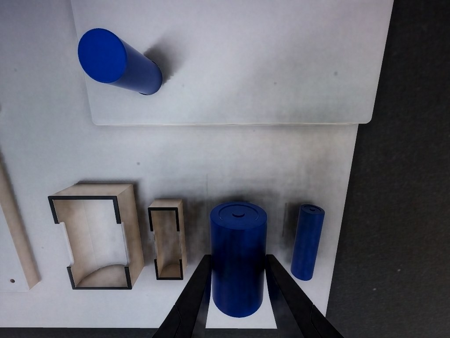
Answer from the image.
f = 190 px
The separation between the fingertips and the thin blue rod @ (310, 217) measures 5.3 centimetres.
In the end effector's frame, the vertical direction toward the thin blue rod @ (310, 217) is up.
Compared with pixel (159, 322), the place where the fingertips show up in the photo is higher.
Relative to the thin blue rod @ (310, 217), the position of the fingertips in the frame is lower.
